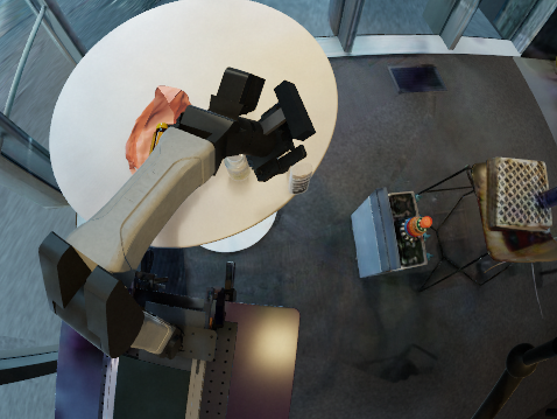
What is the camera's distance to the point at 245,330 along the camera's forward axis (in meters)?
0.676

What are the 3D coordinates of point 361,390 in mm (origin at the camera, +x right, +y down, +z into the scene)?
(486, 1016, 1578)

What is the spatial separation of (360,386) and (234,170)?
150.9 centimetres

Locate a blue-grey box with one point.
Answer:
(379, 207)

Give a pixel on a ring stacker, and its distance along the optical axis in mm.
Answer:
[415,227], 1327 mm

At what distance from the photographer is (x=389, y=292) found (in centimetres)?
173.3

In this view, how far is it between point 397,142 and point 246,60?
142.3 cm

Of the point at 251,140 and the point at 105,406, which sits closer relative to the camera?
the point at 251,140

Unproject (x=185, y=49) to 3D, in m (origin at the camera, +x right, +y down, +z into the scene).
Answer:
(-0.285, -0.501, 0.889)

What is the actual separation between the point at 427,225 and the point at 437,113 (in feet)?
4.003

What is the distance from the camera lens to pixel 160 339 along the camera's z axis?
46.7cm

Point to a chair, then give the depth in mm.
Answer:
[537,249], 1050 mm

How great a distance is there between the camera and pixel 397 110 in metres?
2.058

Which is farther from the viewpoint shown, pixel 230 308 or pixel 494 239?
pixel 494 239

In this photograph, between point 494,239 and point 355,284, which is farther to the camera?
point 355,284

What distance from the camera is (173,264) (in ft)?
5.692

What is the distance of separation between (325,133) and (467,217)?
156.8 centimetres

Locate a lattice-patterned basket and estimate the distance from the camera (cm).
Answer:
(520, 193), 107.0 cm

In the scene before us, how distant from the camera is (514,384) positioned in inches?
8.40

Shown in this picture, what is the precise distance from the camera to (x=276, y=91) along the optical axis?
460 millimetres

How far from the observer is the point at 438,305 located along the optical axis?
171.4 centimetres
